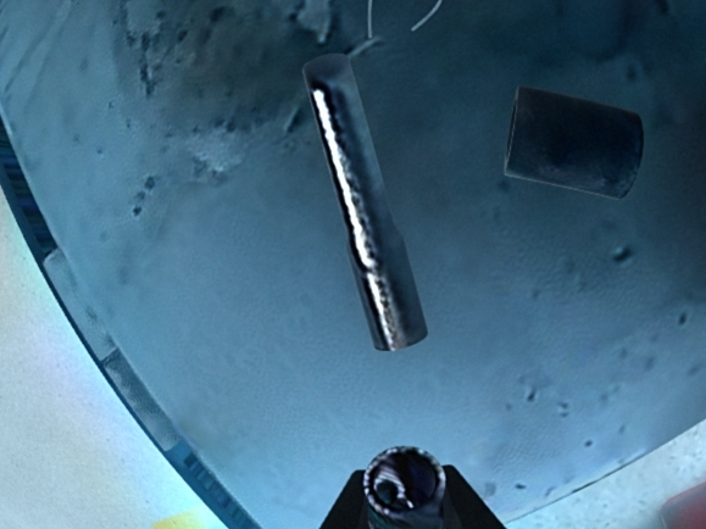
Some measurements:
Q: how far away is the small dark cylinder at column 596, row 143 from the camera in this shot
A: 3.6 inches
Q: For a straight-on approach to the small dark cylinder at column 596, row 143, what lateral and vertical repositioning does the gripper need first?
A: 1.8 inches right; 3.1 inches up
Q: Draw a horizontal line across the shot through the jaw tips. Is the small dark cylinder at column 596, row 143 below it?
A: no
